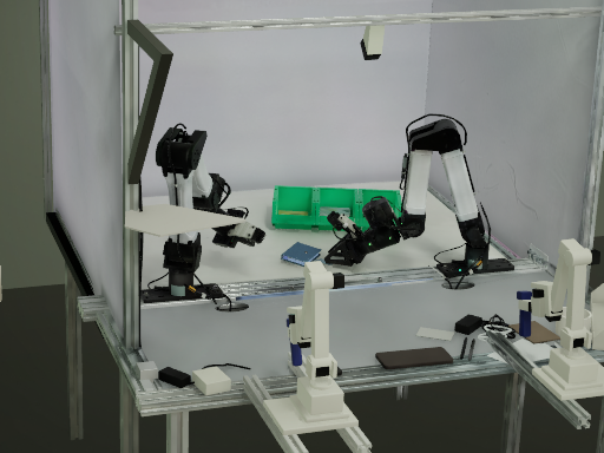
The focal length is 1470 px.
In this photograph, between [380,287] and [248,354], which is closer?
[248,354]

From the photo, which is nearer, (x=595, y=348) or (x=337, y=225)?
(x=595, y=348)

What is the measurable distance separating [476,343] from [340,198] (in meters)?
0.94

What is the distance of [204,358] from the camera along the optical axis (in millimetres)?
3335

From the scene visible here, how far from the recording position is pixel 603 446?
3.58 metres

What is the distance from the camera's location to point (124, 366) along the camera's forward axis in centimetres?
326.8

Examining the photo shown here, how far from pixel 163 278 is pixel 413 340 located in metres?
0.71

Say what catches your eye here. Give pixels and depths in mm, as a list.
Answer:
- small white box (208, 380): 3163 mm
- black charger (472, 322): 3517 mm
- flat dark case (399, 360): 3336 mm
- green bin (291, 202): 4289 mm

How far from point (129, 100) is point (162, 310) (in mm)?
633

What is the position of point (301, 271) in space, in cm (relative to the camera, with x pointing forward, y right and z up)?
(386.7, -0.2, -11.9)

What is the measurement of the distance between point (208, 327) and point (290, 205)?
2.862 feet

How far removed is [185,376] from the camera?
3189mm

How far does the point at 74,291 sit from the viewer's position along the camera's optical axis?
14.373 ft

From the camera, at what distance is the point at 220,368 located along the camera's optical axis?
10.781 ft

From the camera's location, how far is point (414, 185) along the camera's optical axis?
3797 mm

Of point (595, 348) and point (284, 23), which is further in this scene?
point (595, 348)

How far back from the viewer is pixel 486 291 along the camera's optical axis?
376.7 centimetres

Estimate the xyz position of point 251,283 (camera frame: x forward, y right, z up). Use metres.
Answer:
(3.745, -0.127, -0.145)
